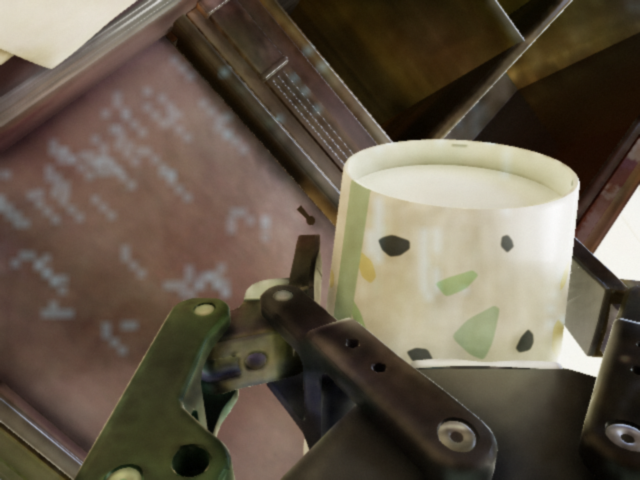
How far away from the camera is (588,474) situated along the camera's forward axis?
0.075 meters

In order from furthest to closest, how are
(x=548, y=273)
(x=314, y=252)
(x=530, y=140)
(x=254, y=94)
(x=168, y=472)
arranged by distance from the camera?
(x=530, y=140)
(x=254, y=94)
(x=314, y=252)
(x=548, y=273)
(x=168, y=472)

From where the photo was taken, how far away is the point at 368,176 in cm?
15.2

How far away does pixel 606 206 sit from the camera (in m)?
0.308

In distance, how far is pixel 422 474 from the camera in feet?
0.245

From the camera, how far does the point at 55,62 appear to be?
6.50 inches

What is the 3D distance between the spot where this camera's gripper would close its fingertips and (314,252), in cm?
4.7

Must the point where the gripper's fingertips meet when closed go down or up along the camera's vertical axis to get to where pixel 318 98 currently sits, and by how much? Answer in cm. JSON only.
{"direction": "up", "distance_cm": 7.5}

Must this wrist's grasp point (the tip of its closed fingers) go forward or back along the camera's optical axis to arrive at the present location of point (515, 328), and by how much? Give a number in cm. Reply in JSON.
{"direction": "back", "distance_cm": 5.6}

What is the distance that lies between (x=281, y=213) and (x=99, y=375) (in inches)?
4.23

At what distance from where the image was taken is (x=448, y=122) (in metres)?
0.271

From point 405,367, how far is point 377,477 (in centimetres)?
2.1

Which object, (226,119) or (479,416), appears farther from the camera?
(226,119)

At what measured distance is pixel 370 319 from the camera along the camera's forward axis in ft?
0.414

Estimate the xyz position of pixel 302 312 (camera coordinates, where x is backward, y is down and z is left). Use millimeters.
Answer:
(-113, 17, 4)

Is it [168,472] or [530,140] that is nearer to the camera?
[168,472]

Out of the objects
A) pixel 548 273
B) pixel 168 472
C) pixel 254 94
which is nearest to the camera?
pixel 168 472

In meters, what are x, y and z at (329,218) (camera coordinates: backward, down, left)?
(-0.261, -0.011, -0.005)

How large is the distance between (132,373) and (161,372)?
128mm

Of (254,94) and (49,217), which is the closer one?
(49,217)

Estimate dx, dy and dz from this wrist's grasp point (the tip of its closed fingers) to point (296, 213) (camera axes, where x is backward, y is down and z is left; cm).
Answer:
(-7.2, -1.7, 4.9)

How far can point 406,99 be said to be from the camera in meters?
0.403

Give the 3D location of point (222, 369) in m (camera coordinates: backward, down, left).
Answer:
(-0.119, 0.031, 0.024)

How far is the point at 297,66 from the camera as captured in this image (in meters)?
0.243

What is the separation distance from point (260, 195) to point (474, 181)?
119mm

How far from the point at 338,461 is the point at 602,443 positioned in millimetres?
39

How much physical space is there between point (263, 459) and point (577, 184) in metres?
0.183
